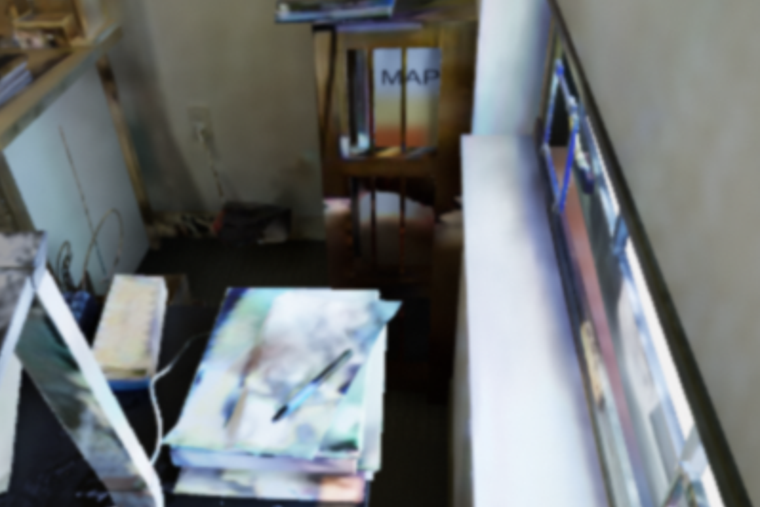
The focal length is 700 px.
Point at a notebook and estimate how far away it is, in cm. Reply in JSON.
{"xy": [340, 467], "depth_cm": 75.8}
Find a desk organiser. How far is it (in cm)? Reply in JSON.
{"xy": [54, 6], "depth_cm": 195.8}
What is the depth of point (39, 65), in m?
1.873
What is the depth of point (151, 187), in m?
2.464
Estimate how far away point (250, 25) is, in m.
2.051
